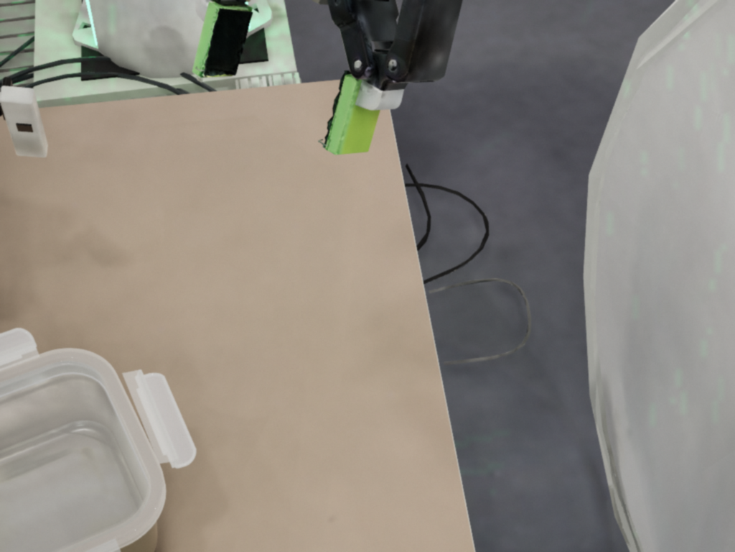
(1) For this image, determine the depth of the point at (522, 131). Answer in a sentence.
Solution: The depth is 226.4 cm.
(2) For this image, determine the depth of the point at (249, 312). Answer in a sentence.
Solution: The depth is 83.3 cm.
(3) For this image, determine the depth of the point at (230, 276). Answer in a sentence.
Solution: The depth is 85.4 cm.
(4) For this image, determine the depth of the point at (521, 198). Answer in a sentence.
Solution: The depth is 215.5 cm.
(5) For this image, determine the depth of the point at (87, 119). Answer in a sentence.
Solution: The depth is 95.7 cm.
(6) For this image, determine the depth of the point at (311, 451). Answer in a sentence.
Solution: The depth is 76.3 cm.
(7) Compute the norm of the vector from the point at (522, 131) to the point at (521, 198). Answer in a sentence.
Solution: That's roughly 16.6 cm.
